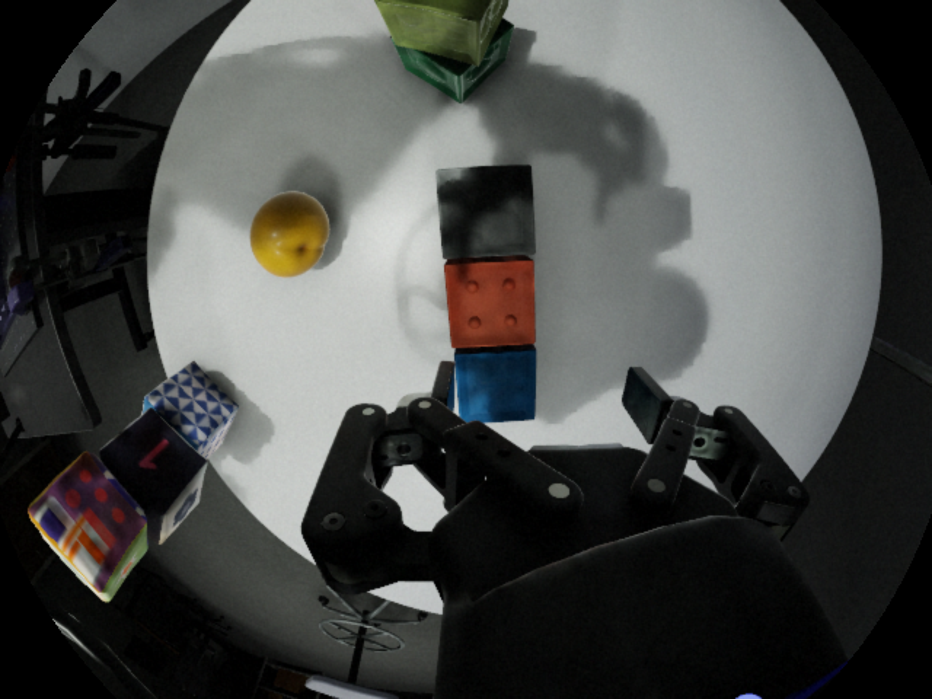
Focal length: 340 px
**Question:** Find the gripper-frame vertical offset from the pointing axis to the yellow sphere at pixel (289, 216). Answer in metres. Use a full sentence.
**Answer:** The up/down move of the end effector in its own frame that lines it up with the yellow sphere at pixel (289, 216) is 0.082 metres up.

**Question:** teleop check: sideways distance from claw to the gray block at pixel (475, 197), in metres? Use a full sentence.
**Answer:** For the fingers to line up with the gray block at pixel (475, 197), the hand should shift 0.034 metres left.

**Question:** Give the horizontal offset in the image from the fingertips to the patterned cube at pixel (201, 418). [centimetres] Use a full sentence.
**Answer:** The off-center distance of the patterned cube at pixel (201, 418) from the gripper centerline is 28.8 centimetres left.

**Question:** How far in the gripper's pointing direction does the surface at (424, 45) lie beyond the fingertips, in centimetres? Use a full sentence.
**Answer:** For the fingertips to be even with the surface at (424, 45), the arm must advance 4.0 centimetres.

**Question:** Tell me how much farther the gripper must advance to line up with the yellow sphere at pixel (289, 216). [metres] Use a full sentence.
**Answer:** The approach depth from the fingertips to the yellow sphere at pixel (289, 216) is about 0.043 metres.

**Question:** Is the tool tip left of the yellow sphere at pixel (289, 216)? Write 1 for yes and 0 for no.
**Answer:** 0

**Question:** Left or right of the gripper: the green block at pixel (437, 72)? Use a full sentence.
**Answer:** With respect to the fingers, the green block at pixel (437, 72) is located on the left.

